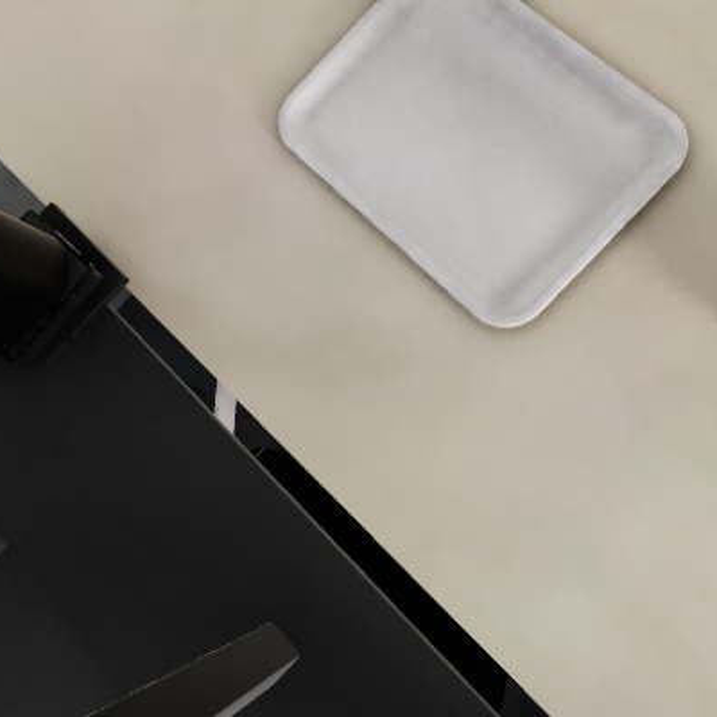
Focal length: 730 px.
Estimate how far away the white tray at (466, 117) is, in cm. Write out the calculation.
Real size ≈ 19.7 cm
Edge pixels: (388, 238), (569, 37)
Apparent size = sqrt((569 - 388)^2 + (238 - 37)^2) = 270 px
Depth = focal length * real size / apparent size = 730 * 19.7 / 270 = 53.3 cm
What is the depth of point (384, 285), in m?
0.542
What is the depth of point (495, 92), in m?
0.546
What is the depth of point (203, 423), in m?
0.522
